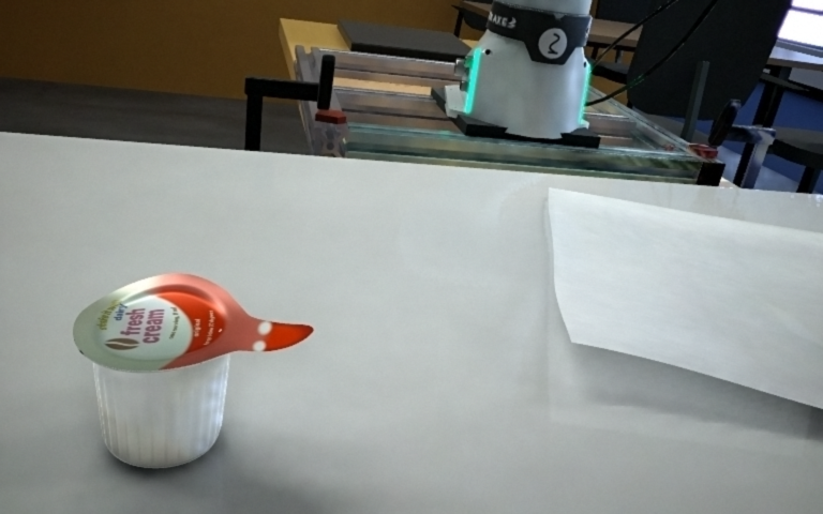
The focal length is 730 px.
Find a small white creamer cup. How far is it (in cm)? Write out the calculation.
Location: (144, 382)
Endpoints: (101, 429), (226, 290)
Size in the image = sqrt((226 - 101)**2 + (429 - 290)**2) = 187 px
True size ~ 3.8 cm
Depth = focal length * true size / size in the image = 730 * 3.8 / 187 = 14.8 cm
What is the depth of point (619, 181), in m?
0.412
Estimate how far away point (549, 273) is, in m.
0.276
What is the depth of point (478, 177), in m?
0.380
